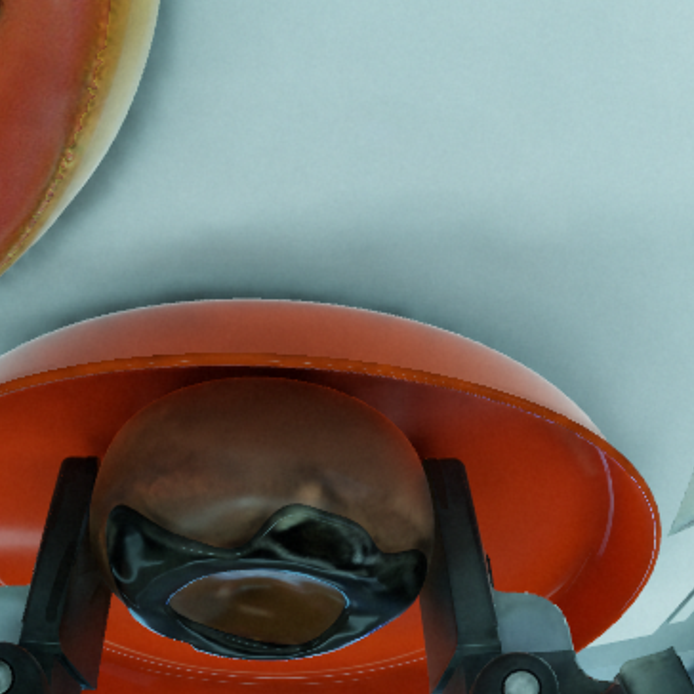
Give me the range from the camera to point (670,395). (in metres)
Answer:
0.115 metres from the camera.
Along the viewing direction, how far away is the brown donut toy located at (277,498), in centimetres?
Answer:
About 7.9 centimetres.
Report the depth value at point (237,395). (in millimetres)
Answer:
Looks like 88 millimetres.
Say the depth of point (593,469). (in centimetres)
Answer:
I'd estimate 12.4 centimetres.
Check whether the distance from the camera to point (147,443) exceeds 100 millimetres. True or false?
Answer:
false
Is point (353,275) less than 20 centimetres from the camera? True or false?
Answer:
true
